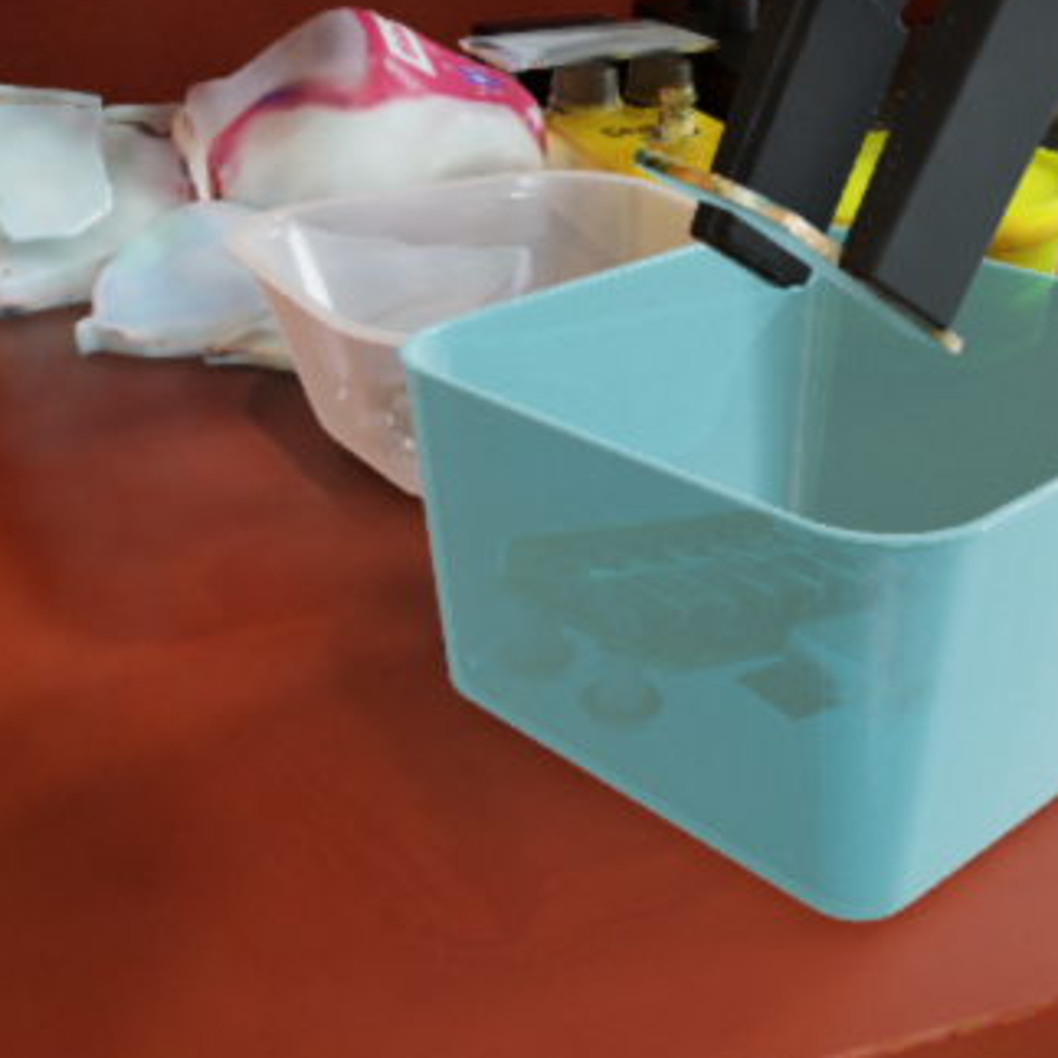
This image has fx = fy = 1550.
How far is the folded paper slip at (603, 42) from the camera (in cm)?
58.5
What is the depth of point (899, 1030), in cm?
20.1
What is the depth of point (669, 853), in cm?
23.4
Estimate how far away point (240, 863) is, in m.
0.23
